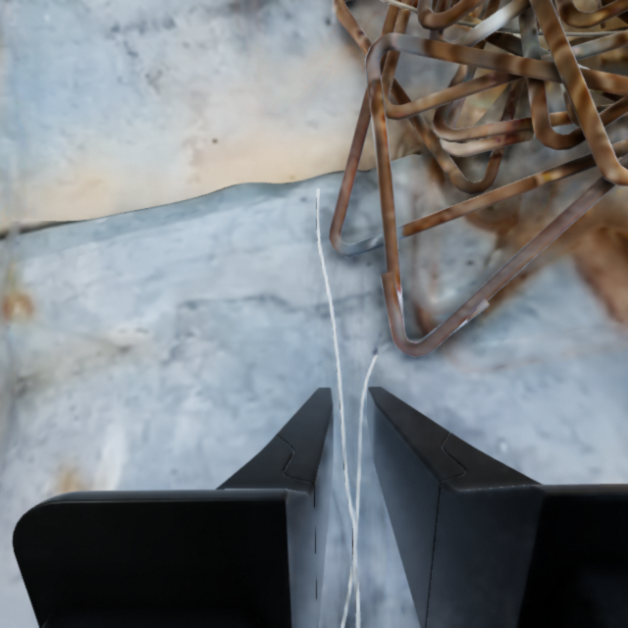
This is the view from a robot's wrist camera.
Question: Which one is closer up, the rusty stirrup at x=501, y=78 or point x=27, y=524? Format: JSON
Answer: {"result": "point x=27, y=524"}

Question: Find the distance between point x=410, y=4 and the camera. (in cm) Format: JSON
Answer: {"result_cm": 14.9}

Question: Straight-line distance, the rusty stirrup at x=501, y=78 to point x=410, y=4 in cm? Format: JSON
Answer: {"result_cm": 5.3}

